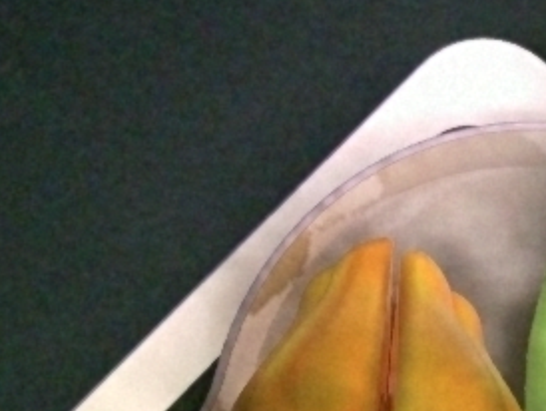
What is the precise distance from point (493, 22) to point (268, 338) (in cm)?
12.4

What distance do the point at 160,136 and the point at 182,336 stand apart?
0.231ft

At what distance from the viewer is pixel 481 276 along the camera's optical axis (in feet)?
0.603

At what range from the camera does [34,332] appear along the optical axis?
227 millimetres

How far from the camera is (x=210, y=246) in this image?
0.755 feet

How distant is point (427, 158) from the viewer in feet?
0.534

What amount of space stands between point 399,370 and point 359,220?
1.93 inches

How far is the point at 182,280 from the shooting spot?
228 millimetres

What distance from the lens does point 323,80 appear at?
0.242 meters

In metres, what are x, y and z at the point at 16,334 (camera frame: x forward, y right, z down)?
(0.228, -0.064, 0.033)

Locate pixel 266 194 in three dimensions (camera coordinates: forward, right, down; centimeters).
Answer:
(23.3, -0.2, -0.3)

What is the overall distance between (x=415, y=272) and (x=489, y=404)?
0.037 m

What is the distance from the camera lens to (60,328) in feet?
0.745

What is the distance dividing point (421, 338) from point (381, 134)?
7.5cm

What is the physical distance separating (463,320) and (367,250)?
2.2 cm

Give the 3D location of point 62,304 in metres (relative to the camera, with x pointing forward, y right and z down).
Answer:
(0.229, -0.053, 0.025)

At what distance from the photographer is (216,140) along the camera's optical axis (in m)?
0.239

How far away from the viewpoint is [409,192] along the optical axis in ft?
0.569
